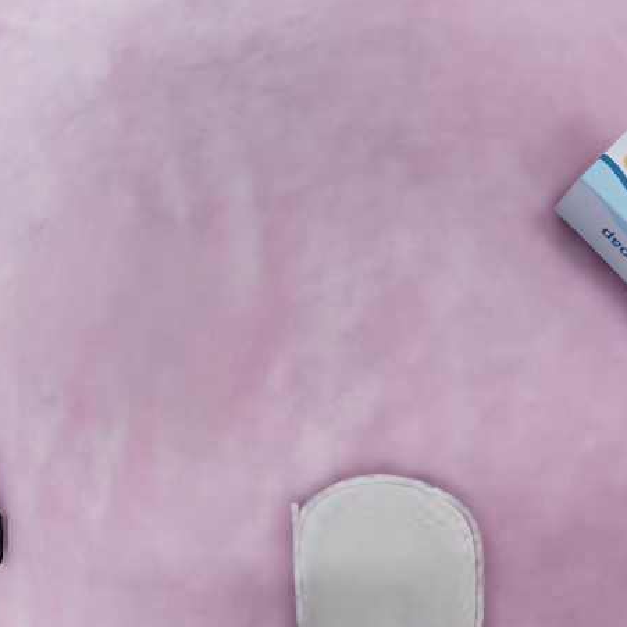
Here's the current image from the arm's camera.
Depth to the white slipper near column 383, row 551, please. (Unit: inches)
About 7 inches from the camera.
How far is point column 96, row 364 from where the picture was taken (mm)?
That's 224 millimetres.
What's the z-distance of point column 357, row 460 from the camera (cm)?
It's about 20 centimetres away.
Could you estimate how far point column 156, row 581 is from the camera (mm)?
About 198 millimetres from the camera.
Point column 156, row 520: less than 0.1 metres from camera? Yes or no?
No.
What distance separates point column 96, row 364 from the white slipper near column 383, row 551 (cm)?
Close to 16 centimetres.
